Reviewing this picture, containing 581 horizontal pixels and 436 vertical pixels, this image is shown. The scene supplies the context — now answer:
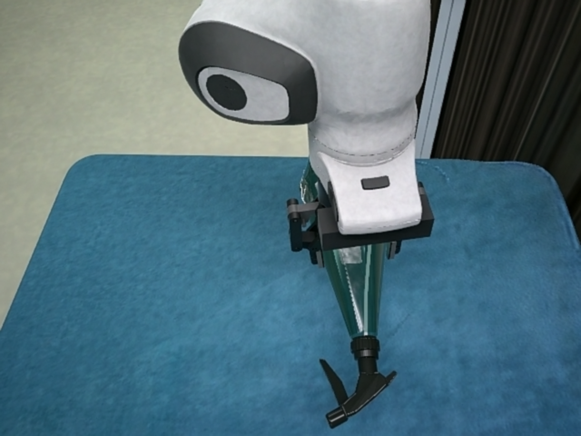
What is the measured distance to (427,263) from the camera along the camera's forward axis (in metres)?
0.719

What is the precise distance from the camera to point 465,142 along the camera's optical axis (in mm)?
1079

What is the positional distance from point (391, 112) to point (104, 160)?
0.614 m

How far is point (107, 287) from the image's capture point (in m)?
0.722

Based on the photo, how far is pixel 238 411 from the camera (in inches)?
24.20

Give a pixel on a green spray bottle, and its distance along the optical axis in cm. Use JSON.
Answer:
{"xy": [357, 271], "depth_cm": 55.3}

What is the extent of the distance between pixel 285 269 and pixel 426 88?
23.39 inches

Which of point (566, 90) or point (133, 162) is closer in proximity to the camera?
point (566, 90)

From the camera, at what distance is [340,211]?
404mm

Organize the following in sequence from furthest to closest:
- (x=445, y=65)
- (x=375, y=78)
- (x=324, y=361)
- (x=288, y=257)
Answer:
(x=445, y=65) > (x=288, y=257) > (x=324, y=361) > (x=375, y=78)

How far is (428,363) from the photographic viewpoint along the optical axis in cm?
63.7

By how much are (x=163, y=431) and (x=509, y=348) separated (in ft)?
1.367

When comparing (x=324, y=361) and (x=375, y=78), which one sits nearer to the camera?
(x=375, y=78)

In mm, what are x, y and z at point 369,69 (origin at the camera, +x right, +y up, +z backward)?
(51, 95, -343)

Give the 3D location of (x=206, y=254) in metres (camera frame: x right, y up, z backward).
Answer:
(-0.117, -0.051, -0.746)

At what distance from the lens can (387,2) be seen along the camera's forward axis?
315mm

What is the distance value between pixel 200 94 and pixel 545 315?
516 millimetres

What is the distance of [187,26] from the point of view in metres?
0.376
